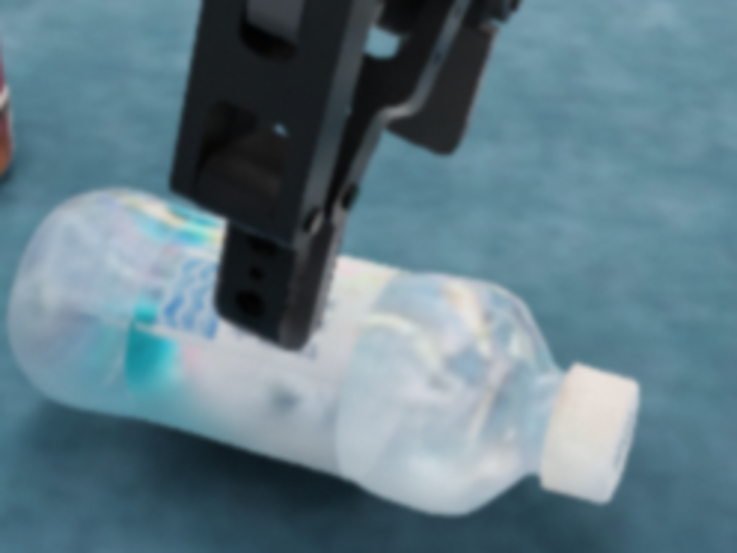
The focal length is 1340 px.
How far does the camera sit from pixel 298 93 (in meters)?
0.213

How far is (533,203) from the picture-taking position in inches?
18.14

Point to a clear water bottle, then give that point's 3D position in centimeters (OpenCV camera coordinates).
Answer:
(114, 292), at (-6.2, 0.4, 33.6)

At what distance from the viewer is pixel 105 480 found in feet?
1.166

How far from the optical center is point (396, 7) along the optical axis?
0.244 m

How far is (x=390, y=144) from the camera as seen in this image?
494 millimetres

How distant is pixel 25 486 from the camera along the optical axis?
35.4cm

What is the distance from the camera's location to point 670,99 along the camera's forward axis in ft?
1.711

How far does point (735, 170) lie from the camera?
0.478 m

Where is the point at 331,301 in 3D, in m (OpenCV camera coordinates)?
(-0.009, 0.006, 0.324)
